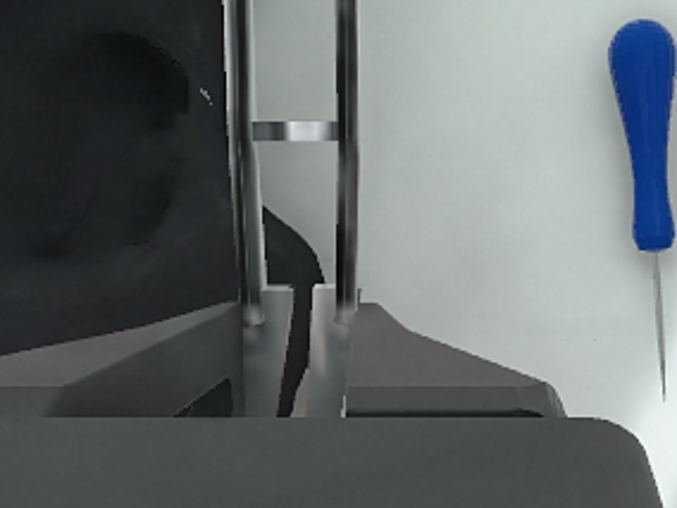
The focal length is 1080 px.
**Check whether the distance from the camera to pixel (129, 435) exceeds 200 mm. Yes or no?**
no

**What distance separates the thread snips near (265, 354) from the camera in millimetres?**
about 171 mm

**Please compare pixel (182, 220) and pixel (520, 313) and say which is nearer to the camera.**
pixel (182, 220)

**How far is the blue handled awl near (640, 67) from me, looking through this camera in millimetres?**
about 319 mm

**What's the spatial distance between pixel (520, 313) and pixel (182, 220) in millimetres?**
about 115 mm

